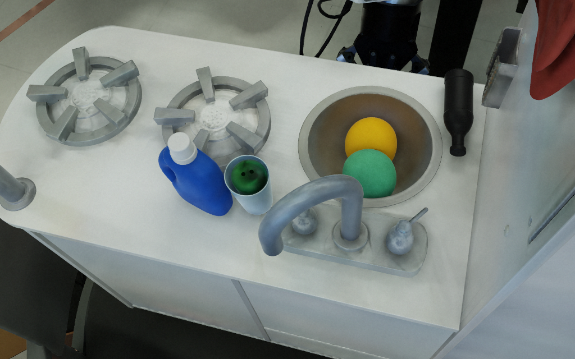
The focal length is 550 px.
What's the straight distance from the blue detergent bottle at (197, 188) over to the black bottle at (456, 79)? I need it in centimeters. Digits only. -> 32.2
Please check if the black bottle at (456, 79)'s width goes beyond 5cm. Write 1 for yes and 0 for no. -> 0
What's the distance from my viewpoint to the tap spout at (310, 191)? I need it in centimeters. Digits only. -> 43.1
